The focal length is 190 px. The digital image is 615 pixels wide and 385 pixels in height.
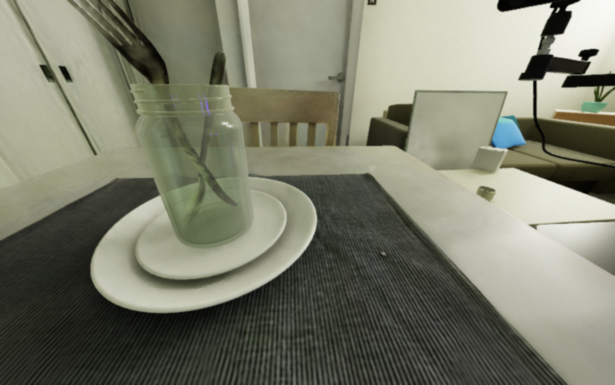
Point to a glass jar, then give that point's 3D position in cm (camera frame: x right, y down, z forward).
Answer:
(201, 134), at (-7.2, -3.9, 13.2)

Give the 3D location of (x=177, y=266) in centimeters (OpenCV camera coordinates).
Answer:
(-10.5, 6.0, 15.7)

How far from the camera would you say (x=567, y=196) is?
922mm

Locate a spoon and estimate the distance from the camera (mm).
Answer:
(219,58), 134 mm

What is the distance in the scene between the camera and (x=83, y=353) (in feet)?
0.388

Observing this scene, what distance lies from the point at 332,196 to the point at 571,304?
0.759 feet

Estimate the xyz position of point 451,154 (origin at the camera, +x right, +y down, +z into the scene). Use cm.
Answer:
(101.1, -26.7, 136.8)

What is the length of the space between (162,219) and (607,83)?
871 mm

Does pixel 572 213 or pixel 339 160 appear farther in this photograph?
pixel 572 213

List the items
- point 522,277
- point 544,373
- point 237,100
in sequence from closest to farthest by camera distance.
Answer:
point 544,373, point 522,277, point 237,100

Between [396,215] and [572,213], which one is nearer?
[396,215]

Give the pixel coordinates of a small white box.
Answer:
(497, 156)

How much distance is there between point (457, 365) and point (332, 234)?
13.0 centimetres

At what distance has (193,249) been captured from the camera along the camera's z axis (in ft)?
0.586

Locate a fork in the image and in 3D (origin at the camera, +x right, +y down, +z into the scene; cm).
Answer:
[153,73], at (-9.3, -7.2, 11.7)

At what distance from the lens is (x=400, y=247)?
7.86 inches

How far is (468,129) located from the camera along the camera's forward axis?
1.312m

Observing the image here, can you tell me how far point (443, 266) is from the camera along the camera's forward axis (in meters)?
0.178

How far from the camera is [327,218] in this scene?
24.2cm

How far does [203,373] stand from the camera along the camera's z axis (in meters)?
0.111

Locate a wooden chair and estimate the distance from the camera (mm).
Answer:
(294,109), 632 mm

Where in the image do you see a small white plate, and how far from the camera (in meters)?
(160, 233), 0.193 meters

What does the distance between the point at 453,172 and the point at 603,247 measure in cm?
109.5
